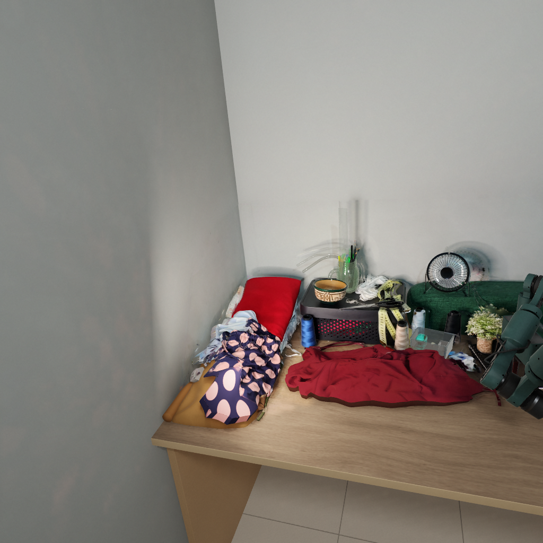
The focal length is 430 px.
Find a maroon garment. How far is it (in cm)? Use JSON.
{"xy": [436, 384], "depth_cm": 123.8}
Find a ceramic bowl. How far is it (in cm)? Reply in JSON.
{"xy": [330, 291], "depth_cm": 147.0}
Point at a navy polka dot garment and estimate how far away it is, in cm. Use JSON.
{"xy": [235, 388], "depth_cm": 118.2}
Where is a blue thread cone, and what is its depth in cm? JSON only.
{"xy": [311, 339], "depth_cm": 150.6}
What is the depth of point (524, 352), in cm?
113.1
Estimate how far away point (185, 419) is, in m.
1.213
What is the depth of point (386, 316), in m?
1.427
